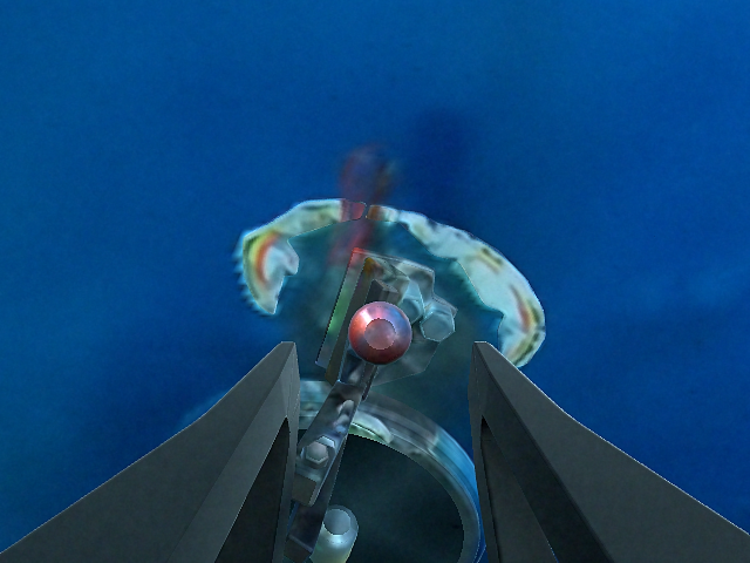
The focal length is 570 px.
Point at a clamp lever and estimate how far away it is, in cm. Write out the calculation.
Location: (374, 327)
Edges: (350, 323), (410, 343)
Size in pixels = √((410 − 350)² + (343 − 323)²) = 63 px
True size ≈ 1.4 cm
Distance from the camera = focal length × true size ÷ size in pixels = 570 × 1.4 ÷ 63 = 12.7 cm
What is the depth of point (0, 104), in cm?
19.7
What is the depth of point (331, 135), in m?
0.186
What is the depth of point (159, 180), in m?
0.202
